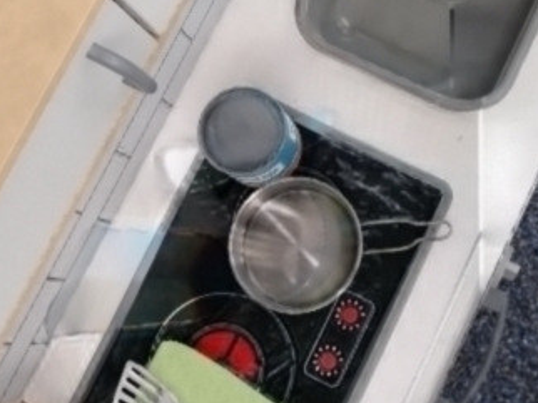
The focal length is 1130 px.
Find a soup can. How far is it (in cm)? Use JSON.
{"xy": [246, 137], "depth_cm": 80.5}
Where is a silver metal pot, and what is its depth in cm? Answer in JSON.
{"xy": [294, 256], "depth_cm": 86.1}
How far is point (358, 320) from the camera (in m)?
0.849
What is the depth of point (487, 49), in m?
0.953
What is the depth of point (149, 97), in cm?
83.9
